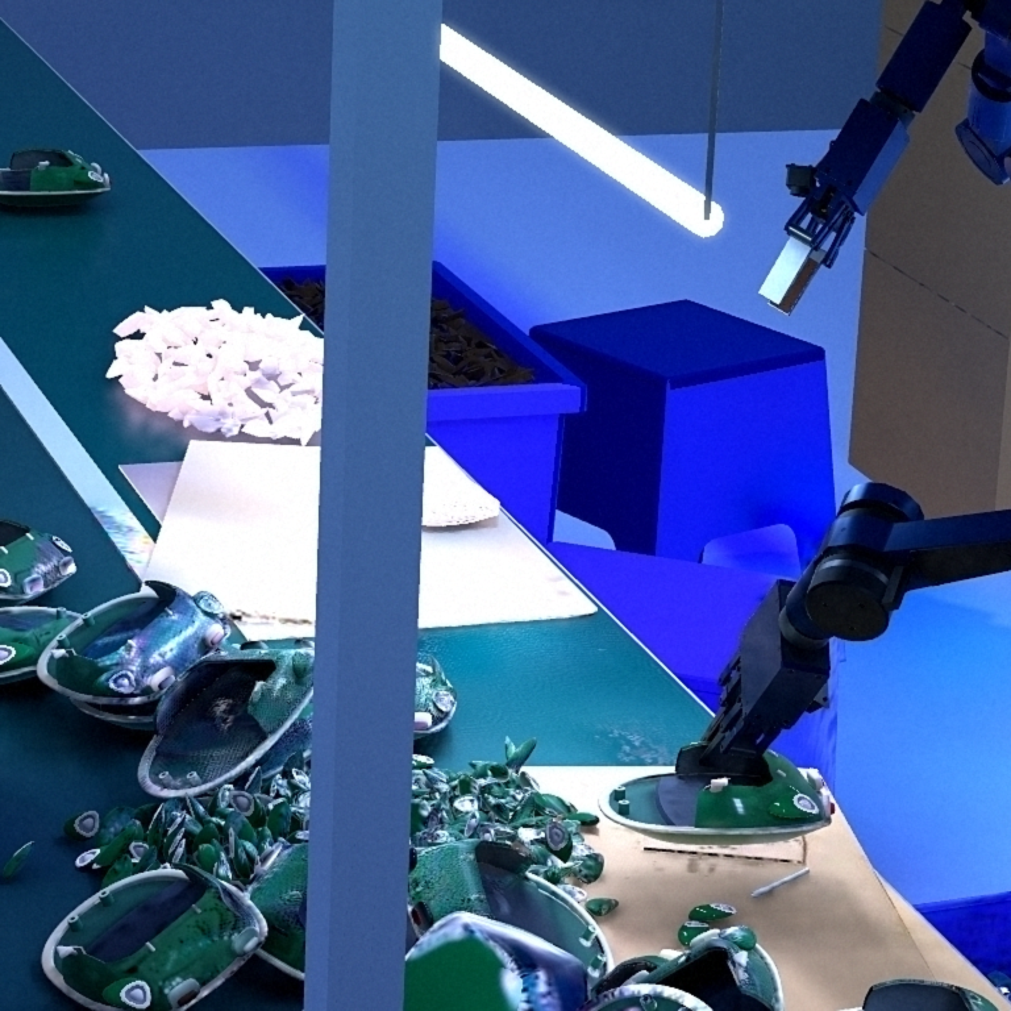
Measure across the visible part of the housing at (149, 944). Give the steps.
Actual span ≈ 13.9 cm
Opposite edges: (76, 1000), (230, 884)
Apparent span = √((230 − 76)² + (1000 − 884)²) = 193 px
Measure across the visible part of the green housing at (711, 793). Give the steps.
Actual span ≈ 17.5 cm
Opposite edges: (600, 793), (822, 793)
Apparent span = 822 − 600 = 222 px
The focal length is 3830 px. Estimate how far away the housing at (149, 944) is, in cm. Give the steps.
Distance from the camera = focal length × actual span / apparent span = 3830 × 13.9 / 193 = 275.8 cm
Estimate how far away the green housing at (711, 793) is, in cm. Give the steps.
Distance from the camera = focal length × actual span / apparent span = 3830 × 17.5 / 222 = 301.9 cm
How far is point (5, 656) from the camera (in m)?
3.311
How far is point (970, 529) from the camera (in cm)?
270.1
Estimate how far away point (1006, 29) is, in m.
3.351
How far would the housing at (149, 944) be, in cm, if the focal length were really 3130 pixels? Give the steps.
Distance from the camera = focal length × actual span / apparent span = 3130 × 13.9 / 193 = 225.4 cm
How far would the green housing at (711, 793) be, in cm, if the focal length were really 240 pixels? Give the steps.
Distance from the camera = focal length × actual span / apparent span = 240 × 17.5 / 222 = 18.9 cm
